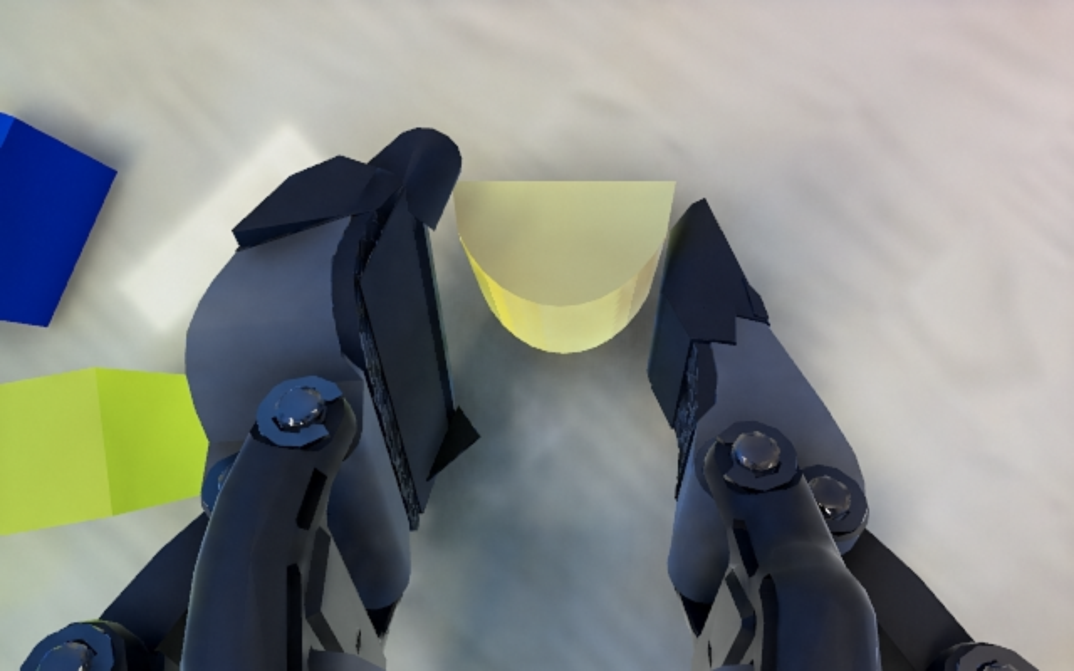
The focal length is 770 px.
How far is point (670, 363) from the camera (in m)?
0.114
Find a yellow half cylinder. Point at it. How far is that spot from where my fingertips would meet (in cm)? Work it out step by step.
Where the fingertips would meet: at (561, 238), depth ≈ 13.1 cm
Yellow half cylinder: at (609, 232), depth ≈ 11.4 cm
Ahead = object depth - fingertip depth = 11.4 - 13.1 = -1.7 cm
Right of the fingertips ≈ 0.7 cm
Down from the fingertips ≈ 0.1 cm
Straight-line distance = √(ahead² + right² + down²) = √((-1.7)² + 0.7² + 0.1²) = 1.8 cm
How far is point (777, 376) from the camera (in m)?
0.101
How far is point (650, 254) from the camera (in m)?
0.113
